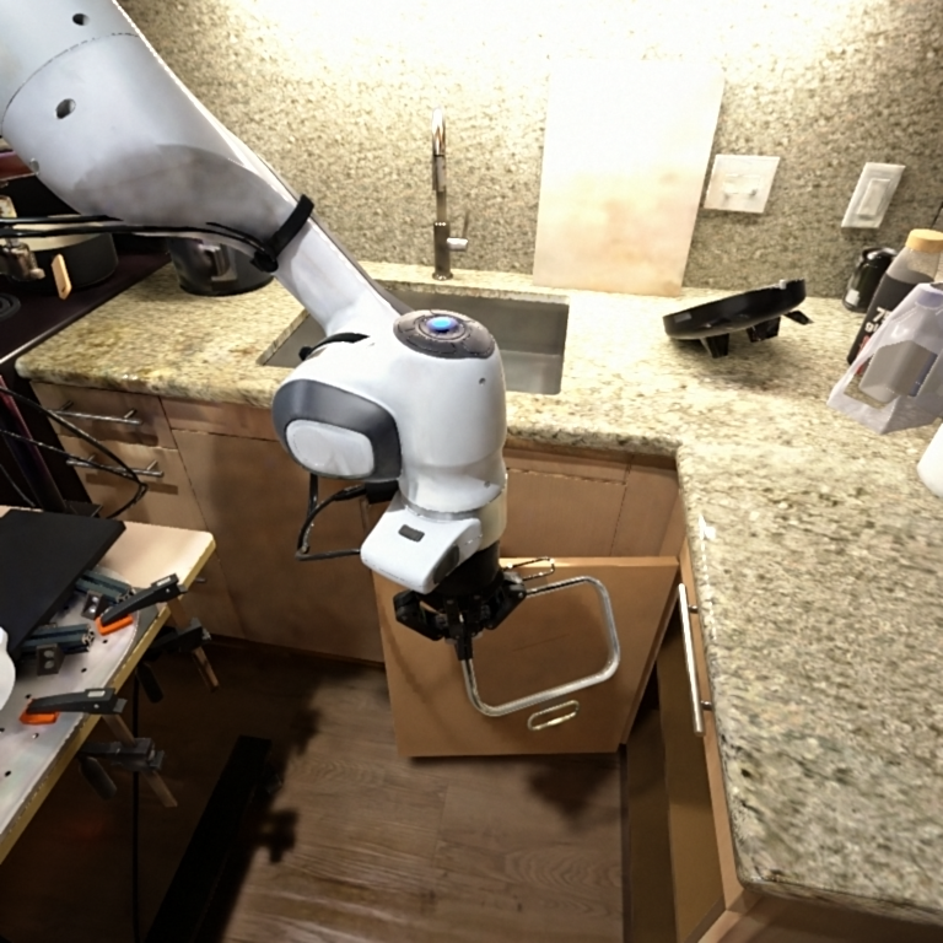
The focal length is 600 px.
Prompt: What would you say the width of the cutting board is, in feet?
Response: 1.0 ft

